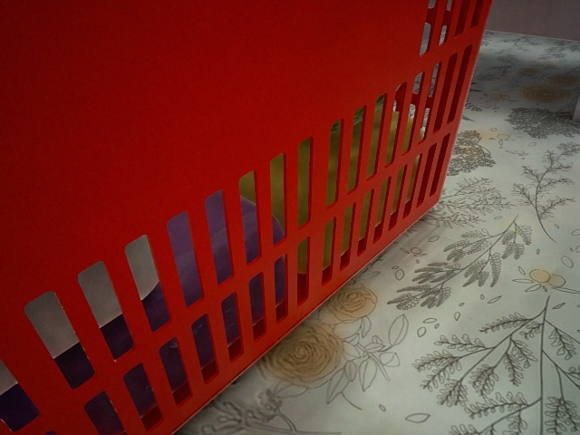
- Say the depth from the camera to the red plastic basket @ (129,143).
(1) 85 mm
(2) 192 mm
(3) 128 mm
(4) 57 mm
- (3)
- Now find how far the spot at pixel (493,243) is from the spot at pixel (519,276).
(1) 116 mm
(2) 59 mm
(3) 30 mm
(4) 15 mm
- (3)
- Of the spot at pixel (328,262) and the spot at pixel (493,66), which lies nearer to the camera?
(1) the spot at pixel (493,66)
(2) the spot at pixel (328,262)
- (2)
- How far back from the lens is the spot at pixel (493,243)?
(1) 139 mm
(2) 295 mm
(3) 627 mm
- (2)
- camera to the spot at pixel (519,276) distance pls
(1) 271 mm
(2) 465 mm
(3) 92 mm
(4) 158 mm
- (1)
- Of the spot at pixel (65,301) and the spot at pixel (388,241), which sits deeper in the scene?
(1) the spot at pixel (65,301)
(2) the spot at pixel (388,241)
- (2)
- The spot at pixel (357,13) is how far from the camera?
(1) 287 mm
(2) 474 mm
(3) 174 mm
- (3)
